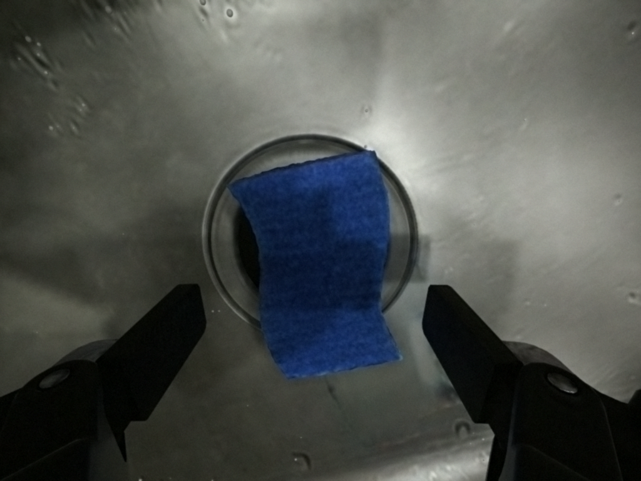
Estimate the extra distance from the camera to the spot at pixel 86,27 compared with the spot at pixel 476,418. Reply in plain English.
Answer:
Just about 3.9 centimeters.
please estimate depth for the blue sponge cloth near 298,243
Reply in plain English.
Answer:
Its depth is about 11.3 centimeters.
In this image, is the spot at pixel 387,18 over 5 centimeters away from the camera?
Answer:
yes
